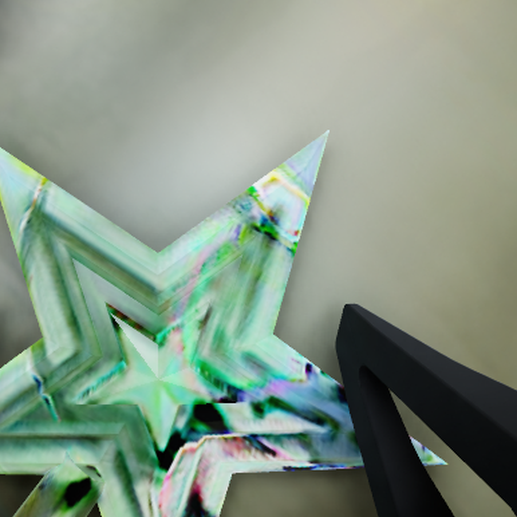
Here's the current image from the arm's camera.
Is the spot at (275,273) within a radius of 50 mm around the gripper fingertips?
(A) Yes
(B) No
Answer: (A) Yes
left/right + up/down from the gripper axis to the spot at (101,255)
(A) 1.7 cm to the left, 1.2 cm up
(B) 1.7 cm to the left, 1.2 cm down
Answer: (A) 1.7 cm to the left, 1.2 cm up
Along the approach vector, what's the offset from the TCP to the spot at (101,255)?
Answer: 1.3 cm.
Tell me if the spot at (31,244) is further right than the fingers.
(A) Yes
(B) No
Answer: (B) No
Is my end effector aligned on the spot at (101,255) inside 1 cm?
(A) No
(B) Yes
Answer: (A) No
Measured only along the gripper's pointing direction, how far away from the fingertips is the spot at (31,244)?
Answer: 1.2 cm.
